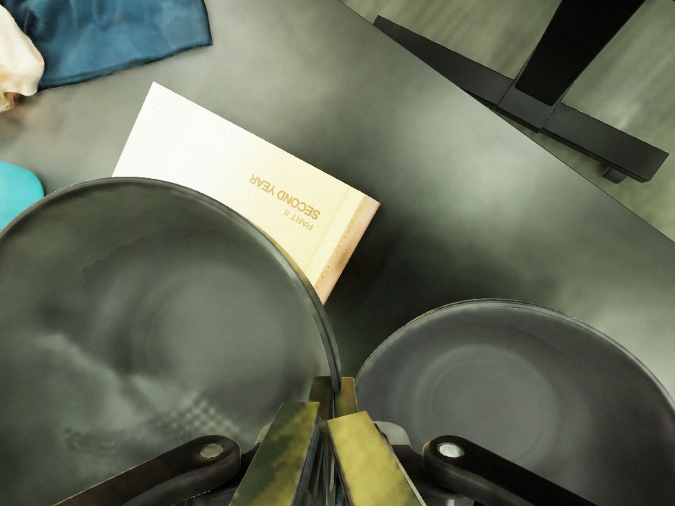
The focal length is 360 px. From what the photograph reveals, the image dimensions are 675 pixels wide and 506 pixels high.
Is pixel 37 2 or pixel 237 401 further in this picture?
pixel 37 2

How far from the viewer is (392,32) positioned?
891mm

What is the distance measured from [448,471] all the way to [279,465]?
0.035 metres

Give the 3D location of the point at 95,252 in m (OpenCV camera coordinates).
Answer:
(-0.118, 0.000, 0.177)

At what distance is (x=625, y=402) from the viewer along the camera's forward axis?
197 mm

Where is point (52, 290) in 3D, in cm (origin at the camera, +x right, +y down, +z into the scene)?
(-13.8, 1.8, 17.6)

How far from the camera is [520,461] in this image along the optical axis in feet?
0.776

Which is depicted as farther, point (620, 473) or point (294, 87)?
point (294, 87)

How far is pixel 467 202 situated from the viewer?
0.260 meters

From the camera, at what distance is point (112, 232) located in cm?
17.1

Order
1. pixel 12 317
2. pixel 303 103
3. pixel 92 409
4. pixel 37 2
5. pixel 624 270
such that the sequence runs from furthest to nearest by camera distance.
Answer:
pixel 37 2 > pixel 303 103 > pixel 624 270 > pixel 92 409 > pixel 12 317

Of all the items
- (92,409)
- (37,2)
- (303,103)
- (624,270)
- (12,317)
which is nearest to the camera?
(12,317)

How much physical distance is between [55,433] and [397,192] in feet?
0.803

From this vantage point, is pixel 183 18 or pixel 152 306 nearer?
pixel 152 306

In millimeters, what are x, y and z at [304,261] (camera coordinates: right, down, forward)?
(-22, 6, 246)

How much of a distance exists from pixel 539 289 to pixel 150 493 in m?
0.254

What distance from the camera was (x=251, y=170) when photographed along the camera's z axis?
254mm

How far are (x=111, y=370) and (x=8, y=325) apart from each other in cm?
5.2

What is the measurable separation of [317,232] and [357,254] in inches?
1.93

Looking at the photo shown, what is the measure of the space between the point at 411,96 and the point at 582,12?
468mm

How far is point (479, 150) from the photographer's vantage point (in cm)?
25.7

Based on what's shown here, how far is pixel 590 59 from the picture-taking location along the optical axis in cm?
60.5

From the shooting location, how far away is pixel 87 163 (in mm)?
338
